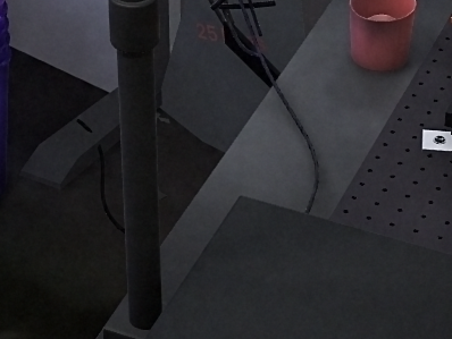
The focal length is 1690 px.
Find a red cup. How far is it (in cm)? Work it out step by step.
Pixel: (375, 39)
Edges: (349, 27), (412, 27)
Apparent size = 412 - 349 = 63 px
Real size ~ 7.2 cm
Depth = focal length * real size / apparent size = 1690 * 7.2 / 63 = 193.1 cm
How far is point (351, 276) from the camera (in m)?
1.602
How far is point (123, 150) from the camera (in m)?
1.542
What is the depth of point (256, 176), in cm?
187.4
